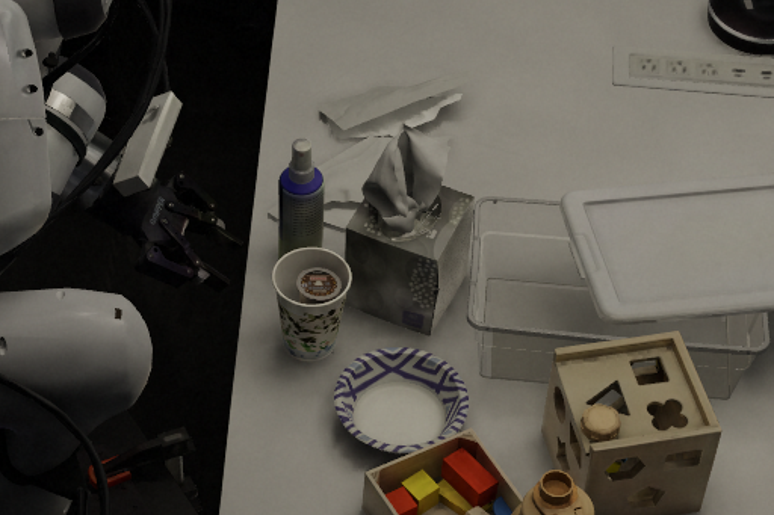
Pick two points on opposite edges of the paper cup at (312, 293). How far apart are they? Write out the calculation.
True size ≈ 13.1 cm
Edge pixels: (312, 247), (312, 360)
Size in pixels = 360 - 247 = 113 px
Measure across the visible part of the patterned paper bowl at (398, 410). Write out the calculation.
True size ≈ 14.7 cm
Edge pixels: (334, 400), (468, 400)
Size in pixels = 468 - 334 = 134 px
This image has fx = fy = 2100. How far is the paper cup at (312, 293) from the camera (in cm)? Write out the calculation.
Distance = focal length × true size / size in pixels = 2100 × 13.1 / 113 = 243.5 cm
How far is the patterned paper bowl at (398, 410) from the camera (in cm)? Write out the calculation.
Distance = focal length × true size / size in pixels = 2100 × 14.7 / 134 = 230.4 cm
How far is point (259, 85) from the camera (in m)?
3.705
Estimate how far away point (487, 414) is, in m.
2.347
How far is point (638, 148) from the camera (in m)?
2.628
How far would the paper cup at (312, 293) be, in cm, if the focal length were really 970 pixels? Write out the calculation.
Distance = focal length × true size / size in pixels = 970 × 13.1 / 113 = 112.5 cm
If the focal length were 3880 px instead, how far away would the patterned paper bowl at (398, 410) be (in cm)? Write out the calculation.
Distance = focal length × true size / size in pixels = 3880 × 14.7 / 134 = 425.6 cm
